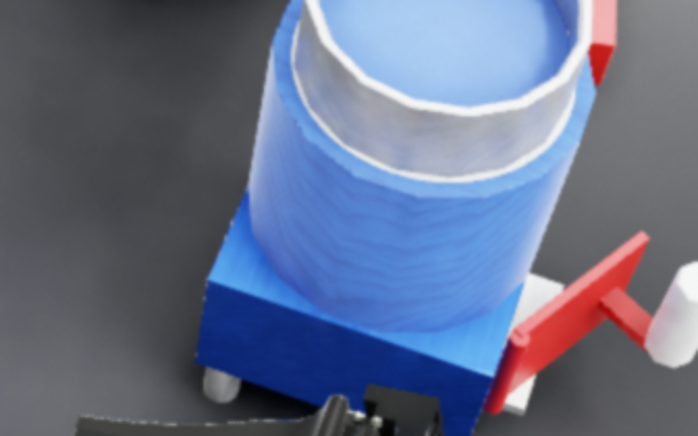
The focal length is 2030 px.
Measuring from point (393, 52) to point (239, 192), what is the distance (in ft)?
0.514

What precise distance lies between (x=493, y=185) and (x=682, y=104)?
0.699 ft

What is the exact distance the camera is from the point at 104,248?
25.45 inches

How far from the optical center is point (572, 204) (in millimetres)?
682

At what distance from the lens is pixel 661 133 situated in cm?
70.4

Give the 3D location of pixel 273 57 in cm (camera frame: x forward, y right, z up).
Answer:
(53.3, -2.0, 4.2)

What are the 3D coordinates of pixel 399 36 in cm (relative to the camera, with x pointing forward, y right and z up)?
(52.4, 1.3, 4.6)

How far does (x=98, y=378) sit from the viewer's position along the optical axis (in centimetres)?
61.9

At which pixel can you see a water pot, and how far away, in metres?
(447, 21), 0.529 metres

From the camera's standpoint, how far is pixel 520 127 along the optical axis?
507 millimetres

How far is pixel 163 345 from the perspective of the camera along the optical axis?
2.063ft

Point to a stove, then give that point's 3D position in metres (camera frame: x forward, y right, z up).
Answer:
[327,308], at (0.563, -0.006, -0.025)

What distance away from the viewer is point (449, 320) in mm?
565

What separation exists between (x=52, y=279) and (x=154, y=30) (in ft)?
0.357

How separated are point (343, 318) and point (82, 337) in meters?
0.102

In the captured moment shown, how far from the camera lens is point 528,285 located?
63.2 centimetres
